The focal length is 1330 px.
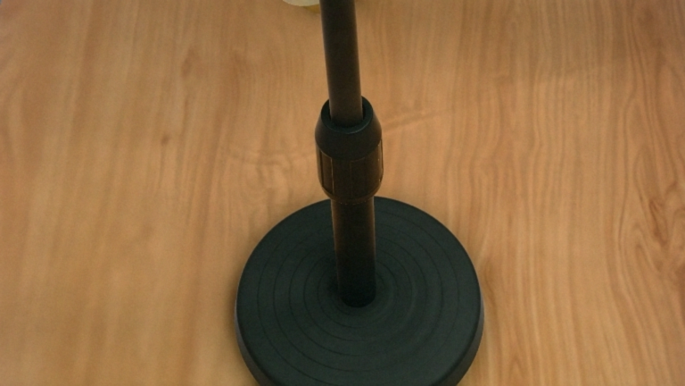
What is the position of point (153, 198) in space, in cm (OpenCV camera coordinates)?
(-9.0, 0.3, 63.5)

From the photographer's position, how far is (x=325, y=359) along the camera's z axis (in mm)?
565

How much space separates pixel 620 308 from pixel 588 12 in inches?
6.75

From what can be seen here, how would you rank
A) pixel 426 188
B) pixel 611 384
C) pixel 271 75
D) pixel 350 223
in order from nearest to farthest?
1. pixel 350 223
2. pixel 611 384
3. pixel 426 188
4. pixel 271 75

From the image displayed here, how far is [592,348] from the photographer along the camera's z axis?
584 mm

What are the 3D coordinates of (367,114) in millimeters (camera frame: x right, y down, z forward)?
(9, -28, 469)

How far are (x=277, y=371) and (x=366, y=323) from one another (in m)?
0.043

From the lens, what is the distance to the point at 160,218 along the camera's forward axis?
0.629m

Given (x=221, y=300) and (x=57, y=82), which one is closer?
(x=221, y=300)

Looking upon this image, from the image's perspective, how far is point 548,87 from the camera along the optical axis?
66.2 centimetres

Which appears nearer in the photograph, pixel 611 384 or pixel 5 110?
pixel 611 384

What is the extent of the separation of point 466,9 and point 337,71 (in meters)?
0.265

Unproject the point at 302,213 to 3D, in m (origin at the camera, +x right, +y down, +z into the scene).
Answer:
(-0.018, 0.010, 0.607)

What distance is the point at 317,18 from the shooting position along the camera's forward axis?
69.2 cm

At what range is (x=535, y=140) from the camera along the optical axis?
2.114 ft

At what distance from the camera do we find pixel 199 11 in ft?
2.289

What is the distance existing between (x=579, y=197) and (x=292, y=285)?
0.145m

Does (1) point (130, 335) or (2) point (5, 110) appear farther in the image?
(2) point (5, 110)

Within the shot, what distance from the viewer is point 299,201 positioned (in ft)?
2.071

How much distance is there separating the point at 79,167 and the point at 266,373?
0.504 ft

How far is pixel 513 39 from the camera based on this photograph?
67.9cm

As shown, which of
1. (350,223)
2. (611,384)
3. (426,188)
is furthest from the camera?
(426,188)

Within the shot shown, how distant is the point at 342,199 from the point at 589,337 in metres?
0.155
